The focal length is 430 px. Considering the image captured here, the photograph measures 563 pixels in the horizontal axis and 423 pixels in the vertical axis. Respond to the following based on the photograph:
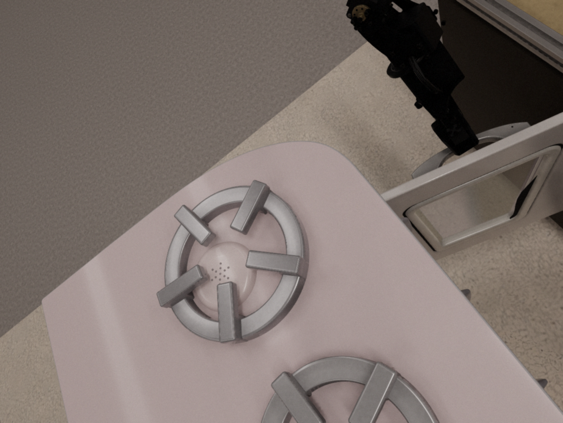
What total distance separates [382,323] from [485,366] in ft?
0.229

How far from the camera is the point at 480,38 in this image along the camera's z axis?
546mm

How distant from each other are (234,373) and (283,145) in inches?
8.04

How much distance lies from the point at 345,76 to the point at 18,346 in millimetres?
1101

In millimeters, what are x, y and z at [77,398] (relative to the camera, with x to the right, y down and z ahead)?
(-189, 172, 394)

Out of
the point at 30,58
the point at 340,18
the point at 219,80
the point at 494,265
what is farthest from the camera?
the point at 30,58

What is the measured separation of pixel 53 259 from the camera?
120.1 cm

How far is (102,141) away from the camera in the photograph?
129.8cm

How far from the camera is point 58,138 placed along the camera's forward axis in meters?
1.396

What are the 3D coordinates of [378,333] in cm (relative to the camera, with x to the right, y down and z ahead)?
(7.0, 8.8, 30.7)

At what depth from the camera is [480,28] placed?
0.530m

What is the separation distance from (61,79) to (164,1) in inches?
18.19

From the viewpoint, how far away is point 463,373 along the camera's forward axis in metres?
0.277

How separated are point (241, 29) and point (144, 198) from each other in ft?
1.817

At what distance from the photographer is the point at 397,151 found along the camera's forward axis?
89.1 cm

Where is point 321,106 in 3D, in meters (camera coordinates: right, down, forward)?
(0.094, -0.249, 1.011)

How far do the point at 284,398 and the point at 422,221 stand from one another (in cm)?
31.4

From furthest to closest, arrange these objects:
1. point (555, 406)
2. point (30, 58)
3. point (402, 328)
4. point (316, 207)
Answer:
point (30, 58) > point (316, 207) > point (402, 328) > point (555, 406)

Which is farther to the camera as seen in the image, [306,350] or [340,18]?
[340,18]

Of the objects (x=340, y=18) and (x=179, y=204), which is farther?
(x=340, y=18)

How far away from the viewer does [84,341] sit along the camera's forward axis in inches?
16.31

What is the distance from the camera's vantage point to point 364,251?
1.090 ft
